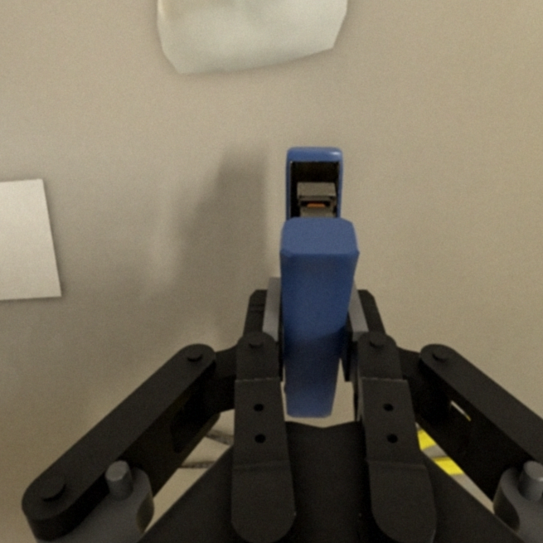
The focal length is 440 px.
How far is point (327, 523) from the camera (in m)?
0.09
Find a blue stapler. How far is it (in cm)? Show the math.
Pixel: (314, 210)
Edges: (281, 282), (353, 282)
Size in pixels = 353 − 281 = 72 px
Physical size ≈ 2.1 cm
Depth = focal length × physical size / size in pixels = 440 × 2.1 / 72 = 12.8 cm
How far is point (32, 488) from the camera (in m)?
0.10
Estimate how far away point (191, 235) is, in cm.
23.7
